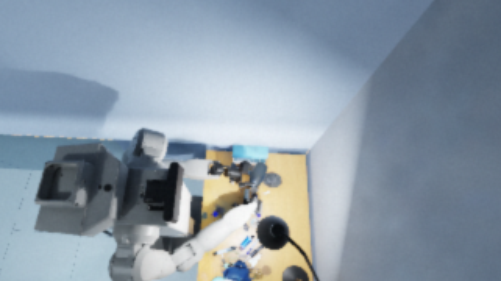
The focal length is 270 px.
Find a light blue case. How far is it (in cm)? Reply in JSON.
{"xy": [255, 152], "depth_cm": 158.2}
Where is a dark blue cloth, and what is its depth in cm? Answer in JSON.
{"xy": [231, 272], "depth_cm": 138.3}
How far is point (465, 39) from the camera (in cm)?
56.0
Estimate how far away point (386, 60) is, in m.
0.850
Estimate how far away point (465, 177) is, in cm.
54.4
